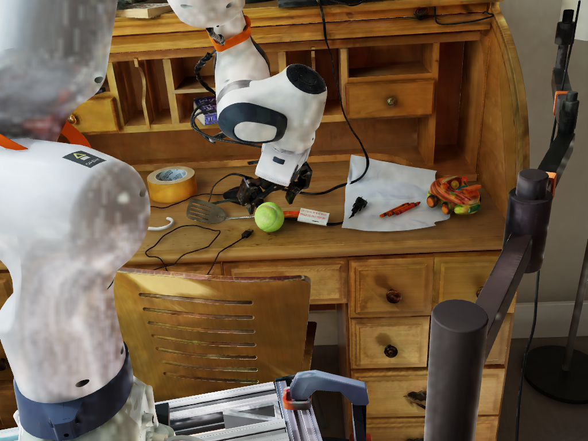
distance from the orange colorful toy seen at [457, 197] to the small drawer seen at [379, 101] is roughly 1 ft
The distance from the camera to the orange colorful toy seen at [457, 197] is 4 ft.
The black power cord seen at [315, 218] sits 4 ft from the camera.
Of the yellow tennis ball seen at [264, 218] and the spot at pixel [485, 420], the one farther from the camera is the spot at pixel [485, 420].
The distance between the lens and the wooden desk seen at [392, 25] is 4 ft.
The range from the camera to the small drawer seen at [379, 101] is 4 ft.
